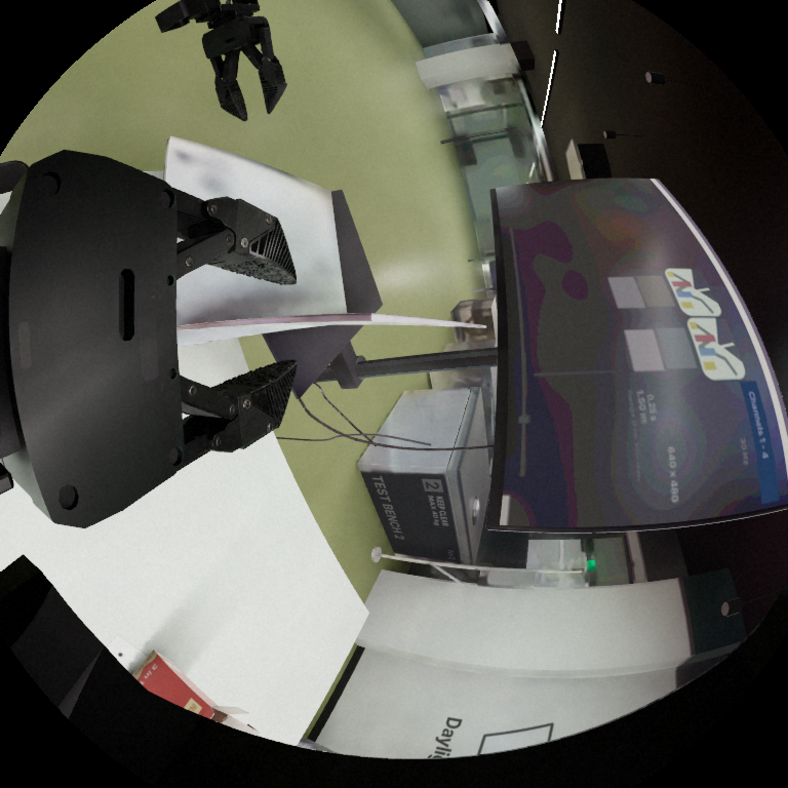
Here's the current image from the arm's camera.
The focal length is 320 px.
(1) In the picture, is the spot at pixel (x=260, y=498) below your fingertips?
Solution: yes
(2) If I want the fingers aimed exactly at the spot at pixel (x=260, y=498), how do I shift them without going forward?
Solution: left: 20.9 centimeters, down: 30.1 centimeters
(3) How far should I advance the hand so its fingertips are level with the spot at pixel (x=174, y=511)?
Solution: 7.8 centimeters
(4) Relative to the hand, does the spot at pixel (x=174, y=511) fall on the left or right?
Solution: left
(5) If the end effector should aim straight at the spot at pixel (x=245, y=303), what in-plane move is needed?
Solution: left: 14.7 centimeters, up: 3.1 centimeters
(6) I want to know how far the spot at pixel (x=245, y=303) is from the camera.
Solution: 36.8 centimeters
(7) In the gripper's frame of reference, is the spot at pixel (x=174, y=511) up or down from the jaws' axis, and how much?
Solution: down: 24.7 centimeters
